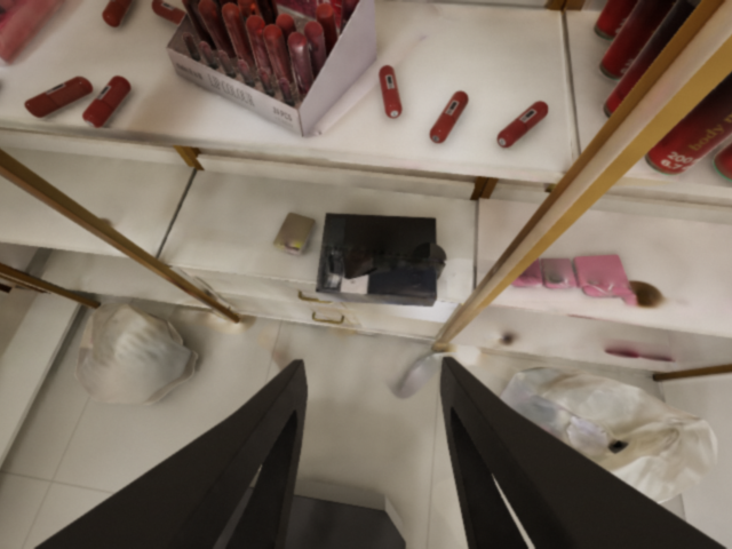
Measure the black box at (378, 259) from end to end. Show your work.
True size ≈ 30.0 cm
Opposite edges: (320, 256), (446, 263)
Apparent size = sqrt((446 - 320)^2 + (263 - 256)^2) = 126 px
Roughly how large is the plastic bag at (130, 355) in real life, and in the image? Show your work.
True size ≈ 42.9 cm
Opposite edges: (80, 346), (194, 367)
Apparent size = sqrt((194 - 80)^2 + (367 - 346)^2) = 116 px
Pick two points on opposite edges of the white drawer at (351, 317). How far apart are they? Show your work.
True size ≈ 75.9 cm
Opposite edges: (226, 300), (439, 330)
Apparent size = sqrt((439 - 226)^2 + (330 - 300)^2) = 215 px
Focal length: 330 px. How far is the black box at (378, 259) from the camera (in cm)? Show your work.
Distance = focal length * true size / apparent size = 330 * 30.0 / 126 = 78.6 cm
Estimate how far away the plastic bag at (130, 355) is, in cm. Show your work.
Distance = focal length * true size / apparent size = 330 * 42.9 / 116 = 122.0 cm
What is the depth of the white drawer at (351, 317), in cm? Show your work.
Distance = focal length * true size / apparent size = 330 * 75.9 / 215 = 116.5 cm
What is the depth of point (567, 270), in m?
0.83
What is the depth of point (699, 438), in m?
0.83
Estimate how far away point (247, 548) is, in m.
0.08
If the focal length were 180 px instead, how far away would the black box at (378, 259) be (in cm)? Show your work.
Distance = focal length * true size / apparent size = 180 * 30.0 / 126 = 42.9 cm
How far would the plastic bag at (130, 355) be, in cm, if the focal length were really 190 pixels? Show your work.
Distance = focal length * true size / apparent size = 190 * 42.9 / 116 = 70.3 cm
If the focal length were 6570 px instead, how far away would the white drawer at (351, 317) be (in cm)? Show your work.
Distance = focal length * true size / apparent size = 6570 * 75.9 / 215 = 2319.4 cm
